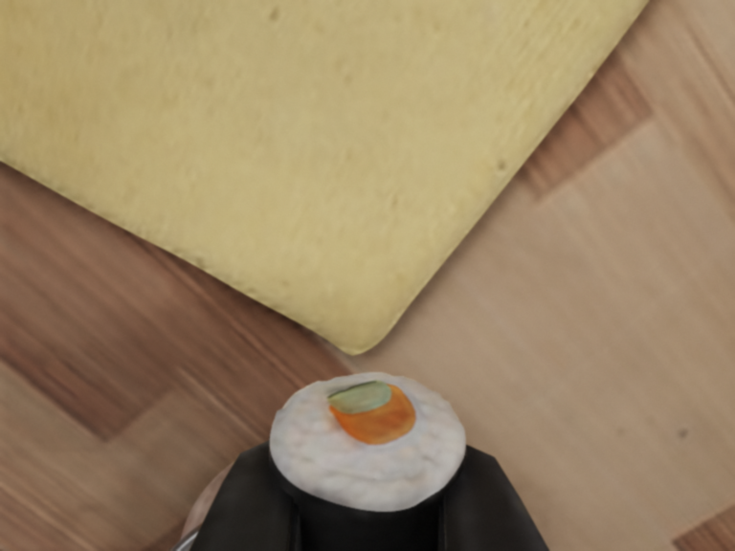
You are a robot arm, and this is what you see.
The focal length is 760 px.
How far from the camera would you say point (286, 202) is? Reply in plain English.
Point (286, 202) is at a depth of 15.7 centimetres.
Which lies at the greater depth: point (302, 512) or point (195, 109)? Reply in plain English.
Comparing point (195, 109) and point (302, 512), the more distant object is point (195, 109).
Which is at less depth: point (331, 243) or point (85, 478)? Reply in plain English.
Measured from the camera, the closer of point (331, 243) and point (85, 478) is point (331, 243).
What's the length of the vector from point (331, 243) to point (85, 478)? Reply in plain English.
The straight-line distance between point (331, 243) and point (85, 478) is 9.6 centimetres.
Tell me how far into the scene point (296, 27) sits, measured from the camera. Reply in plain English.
Point (296, 27) lies at roughly 14.2 centimetres from the camera.
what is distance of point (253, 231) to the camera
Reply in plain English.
The depth of point (253, 231) is 15.9 centimetres.
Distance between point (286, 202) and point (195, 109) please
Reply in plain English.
Measured in 3D, the distance from point (286, 202) to point (195, 109) is 2.6 centimetres.
